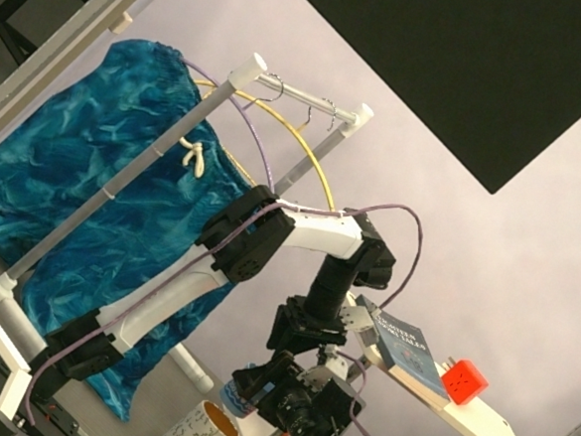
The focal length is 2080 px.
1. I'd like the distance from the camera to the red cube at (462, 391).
3.7 m.
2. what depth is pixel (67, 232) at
3.3 m.
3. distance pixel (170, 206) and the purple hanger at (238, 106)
0.2 m.
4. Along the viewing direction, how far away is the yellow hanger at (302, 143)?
3.6 m.
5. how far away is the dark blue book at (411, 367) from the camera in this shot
3.5 m.
